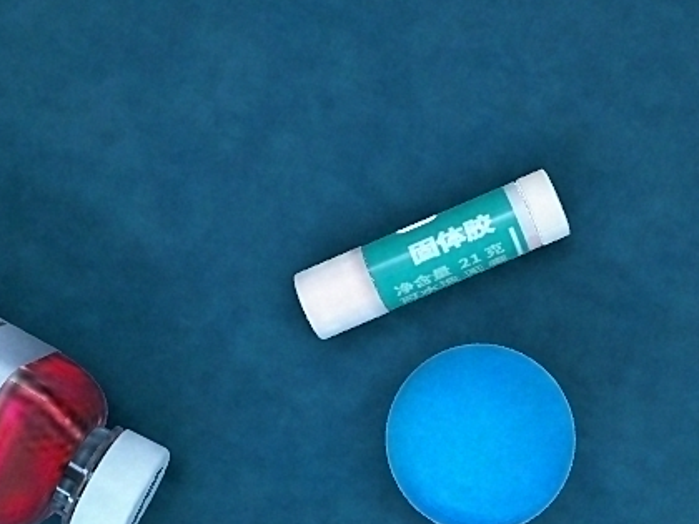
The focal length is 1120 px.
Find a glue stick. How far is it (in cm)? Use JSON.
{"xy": [418, 260], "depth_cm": 38.1}
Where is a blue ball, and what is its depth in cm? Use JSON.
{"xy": [488, 464], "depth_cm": 35.0}
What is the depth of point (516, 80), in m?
0.398
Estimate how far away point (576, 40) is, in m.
0.396
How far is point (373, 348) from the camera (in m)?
0.411
